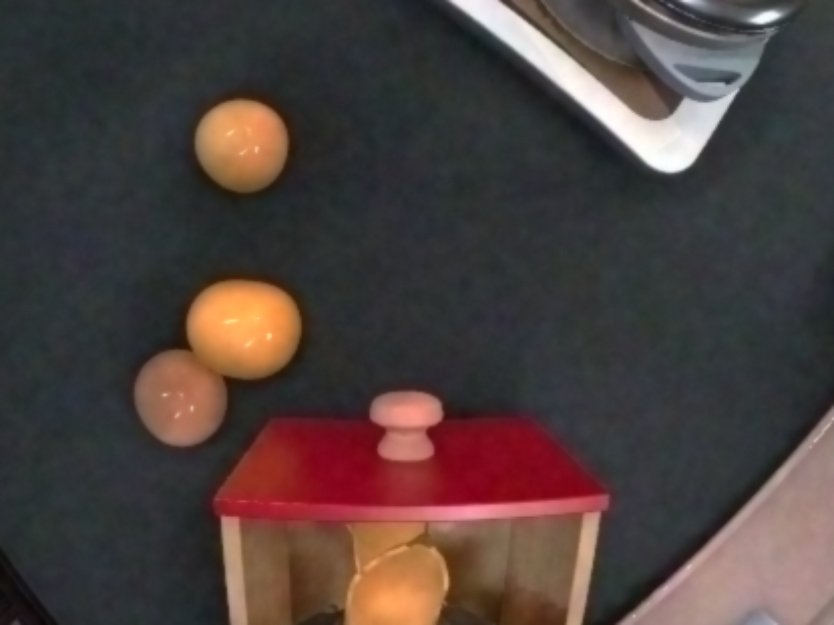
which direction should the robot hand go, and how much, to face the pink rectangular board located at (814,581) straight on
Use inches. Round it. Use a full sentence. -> To face the pink rectangular board located at (814,581) head-on, the hand should translate 11 inches right and 3 inches down.
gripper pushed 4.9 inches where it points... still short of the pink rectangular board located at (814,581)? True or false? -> False
